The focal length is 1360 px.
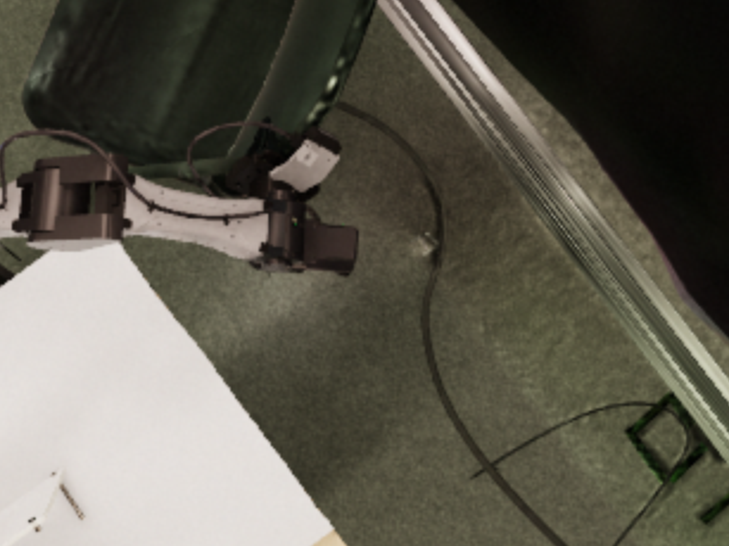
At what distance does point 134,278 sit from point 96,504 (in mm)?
286

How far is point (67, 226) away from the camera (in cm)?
140.3

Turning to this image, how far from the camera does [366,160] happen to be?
2.421 metres

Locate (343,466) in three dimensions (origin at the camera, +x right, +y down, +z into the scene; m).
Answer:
(-0.037, 0.330, 2.338)

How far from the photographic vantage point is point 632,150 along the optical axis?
7.136ft

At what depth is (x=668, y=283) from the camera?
2.409 m

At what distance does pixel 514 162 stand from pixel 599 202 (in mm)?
167

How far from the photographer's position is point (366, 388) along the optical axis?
7.743 ft

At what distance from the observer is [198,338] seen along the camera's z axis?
92.94 inches

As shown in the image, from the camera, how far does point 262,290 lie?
2.378 meters

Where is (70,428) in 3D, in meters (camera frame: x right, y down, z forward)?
(-0.369, 0.195, 1.705)

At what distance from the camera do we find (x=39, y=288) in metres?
1.729

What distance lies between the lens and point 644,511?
2.339m

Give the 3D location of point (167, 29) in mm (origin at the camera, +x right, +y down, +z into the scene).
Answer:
(-290, -358, 1988)
